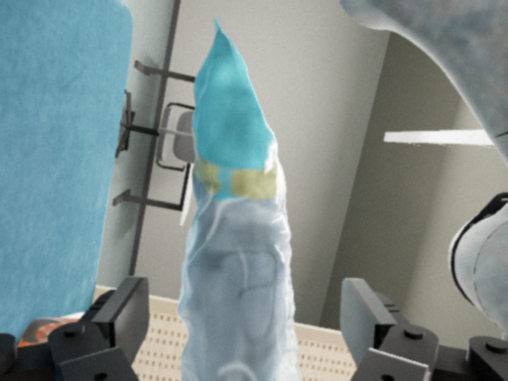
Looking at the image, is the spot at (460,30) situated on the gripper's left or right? right
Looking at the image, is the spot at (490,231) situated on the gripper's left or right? right
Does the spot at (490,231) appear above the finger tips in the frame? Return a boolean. true
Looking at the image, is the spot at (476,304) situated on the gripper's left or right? right
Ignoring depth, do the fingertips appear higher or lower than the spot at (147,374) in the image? higher
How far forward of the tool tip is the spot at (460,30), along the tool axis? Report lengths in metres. approx. 0.188 m
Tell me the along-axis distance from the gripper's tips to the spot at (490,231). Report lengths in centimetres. approx. 18.8 cm
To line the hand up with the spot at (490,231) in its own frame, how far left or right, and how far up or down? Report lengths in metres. right by 0.210 m; down by 0.026 m
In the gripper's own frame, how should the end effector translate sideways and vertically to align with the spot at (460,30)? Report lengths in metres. right by 0.171 m; up by 0.139 m
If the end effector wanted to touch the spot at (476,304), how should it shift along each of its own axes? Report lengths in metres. right by 0.205 m; down by 0.092 m; forward by 0.189 m
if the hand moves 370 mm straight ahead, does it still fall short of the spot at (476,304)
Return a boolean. false
